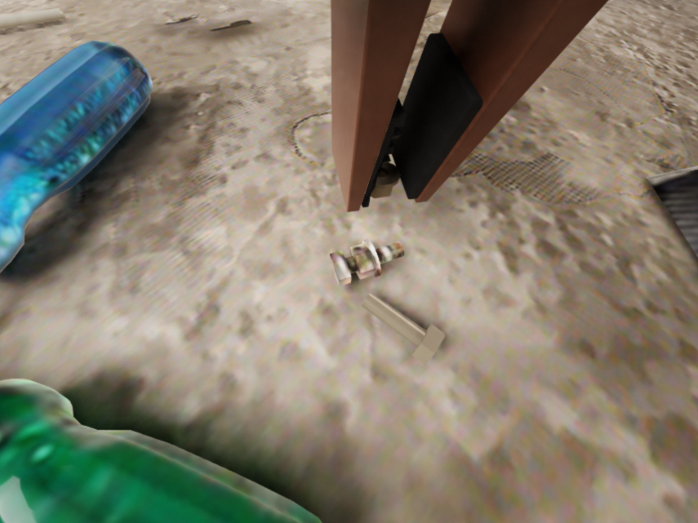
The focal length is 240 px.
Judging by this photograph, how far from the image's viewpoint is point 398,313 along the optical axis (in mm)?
84

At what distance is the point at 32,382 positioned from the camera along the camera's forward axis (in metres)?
0.061

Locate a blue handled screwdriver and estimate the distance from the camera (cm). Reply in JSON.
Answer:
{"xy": [101, 79], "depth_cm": 9.7}

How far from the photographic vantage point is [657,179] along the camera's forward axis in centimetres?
12.3

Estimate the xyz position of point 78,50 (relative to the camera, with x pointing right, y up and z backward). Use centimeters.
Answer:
(-12.8, 10.0, -9.6)

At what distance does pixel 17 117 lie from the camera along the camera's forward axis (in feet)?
0.254

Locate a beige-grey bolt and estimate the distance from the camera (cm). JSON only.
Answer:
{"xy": [396, 320], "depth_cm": 8.3}

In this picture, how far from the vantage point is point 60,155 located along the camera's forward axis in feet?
0.281

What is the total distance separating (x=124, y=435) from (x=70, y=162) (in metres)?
0.109

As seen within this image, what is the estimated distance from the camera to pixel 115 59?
10.2 cm

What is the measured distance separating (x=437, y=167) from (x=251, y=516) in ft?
0.296

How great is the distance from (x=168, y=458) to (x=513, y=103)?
0.352 feet

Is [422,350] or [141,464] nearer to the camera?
[141,464]

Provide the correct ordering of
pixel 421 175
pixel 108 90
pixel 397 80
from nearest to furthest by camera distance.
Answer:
pixel 397 80 → pixel 421 175 → pixel 108 90

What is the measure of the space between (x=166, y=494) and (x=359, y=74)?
0.086 meters

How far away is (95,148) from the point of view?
0.097m

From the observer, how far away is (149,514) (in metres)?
0.046

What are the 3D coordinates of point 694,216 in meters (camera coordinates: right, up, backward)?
(0.137, 0.020, -0.111)

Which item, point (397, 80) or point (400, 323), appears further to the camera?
point (400, 323)
